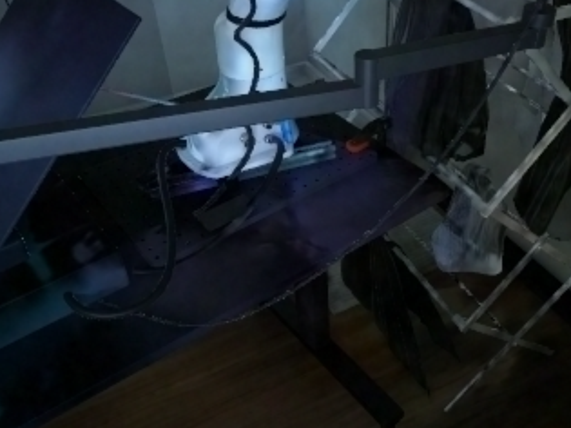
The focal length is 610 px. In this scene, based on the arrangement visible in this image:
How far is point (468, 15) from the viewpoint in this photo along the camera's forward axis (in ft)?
3.347

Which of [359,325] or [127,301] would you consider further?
[359,325]

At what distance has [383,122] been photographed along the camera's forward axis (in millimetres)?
1148

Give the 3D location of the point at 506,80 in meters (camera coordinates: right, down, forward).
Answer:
(0.576, -0.347, 1.513)

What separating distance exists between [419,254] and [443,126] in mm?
869

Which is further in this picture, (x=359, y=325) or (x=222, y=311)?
(x=359, y=325)

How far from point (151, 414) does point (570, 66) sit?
1.308 meters

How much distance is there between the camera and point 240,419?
158.5 cm

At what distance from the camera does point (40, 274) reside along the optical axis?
2.807ft

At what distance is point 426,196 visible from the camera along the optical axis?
1.036 meters

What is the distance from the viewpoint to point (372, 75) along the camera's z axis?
49.8 centimetres

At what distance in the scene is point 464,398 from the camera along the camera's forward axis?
1559mm

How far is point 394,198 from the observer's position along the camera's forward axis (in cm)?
103.8

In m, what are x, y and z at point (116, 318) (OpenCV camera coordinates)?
(-0.226, 0.142, 0.864)

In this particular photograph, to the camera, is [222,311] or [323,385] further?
[323,385]

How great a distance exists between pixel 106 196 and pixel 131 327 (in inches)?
11.64

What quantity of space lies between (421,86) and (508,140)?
72.8 centimetres
